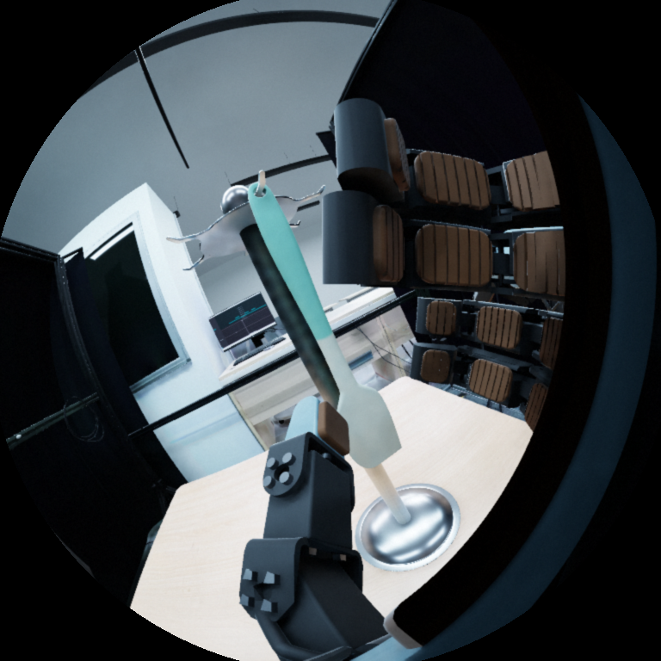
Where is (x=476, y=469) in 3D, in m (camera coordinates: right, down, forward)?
(0.213, 0.203, 0.257)

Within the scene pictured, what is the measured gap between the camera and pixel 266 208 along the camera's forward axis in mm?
121

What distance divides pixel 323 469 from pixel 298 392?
1.54 metres

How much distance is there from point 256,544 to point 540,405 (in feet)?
0.34

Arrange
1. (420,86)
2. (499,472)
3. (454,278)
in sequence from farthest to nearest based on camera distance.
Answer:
(420,86), (499,472), (454,278)

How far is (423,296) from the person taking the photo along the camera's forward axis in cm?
131.8

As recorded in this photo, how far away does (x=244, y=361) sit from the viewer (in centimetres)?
163.3

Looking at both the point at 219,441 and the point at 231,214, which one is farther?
the point at 219,441

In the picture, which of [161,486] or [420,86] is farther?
[161,486]

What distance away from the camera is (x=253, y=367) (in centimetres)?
143.9

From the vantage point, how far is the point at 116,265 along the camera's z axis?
3.822ft

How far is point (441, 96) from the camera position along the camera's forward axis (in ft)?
2.05

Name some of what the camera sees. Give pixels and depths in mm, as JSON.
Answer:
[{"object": "utensil stand", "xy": [399, 515], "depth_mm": 213}, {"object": "teal handled spatula", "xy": [367, 447], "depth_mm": 147}]

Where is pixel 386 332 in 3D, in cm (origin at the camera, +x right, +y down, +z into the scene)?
(40.8, 1.6, 167.6)

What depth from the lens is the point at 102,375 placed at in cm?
96.2

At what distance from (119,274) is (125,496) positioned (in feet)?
5.19

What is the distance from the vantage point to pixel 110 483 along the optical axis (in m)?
0.85

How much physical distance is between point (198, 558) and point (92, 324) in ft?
4.91
